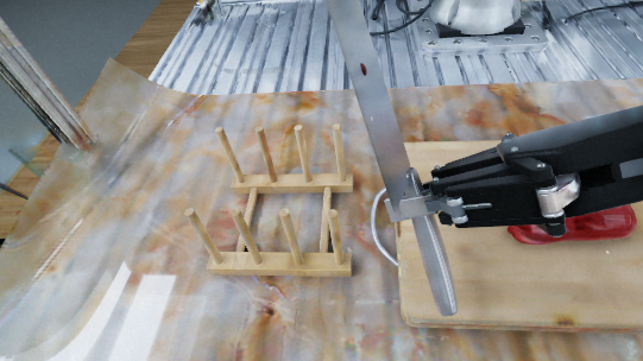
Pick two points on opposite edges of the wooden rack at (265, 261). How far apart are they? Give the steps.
True size ≈ 14.7 cm
Edge pixels: (268, 144), (268, 275)
Size in pixels = 275 - 144 = 131 px
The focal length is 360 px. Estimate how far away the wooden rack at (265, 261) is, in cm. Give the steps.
Depth = focal length × true size / size in pixels = 360 × 14.7 / 131 = 40.4 cm
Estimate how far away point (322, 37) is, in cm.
73.0
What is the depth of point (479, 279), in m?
0.354
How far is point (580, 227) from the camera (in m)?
0.363
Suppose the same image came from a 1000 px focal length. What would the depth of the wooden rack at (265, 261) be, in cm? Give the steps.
Depth = focal length × true size / size in pixels = 1000 × 14.7 / 131 = 112.2 cm
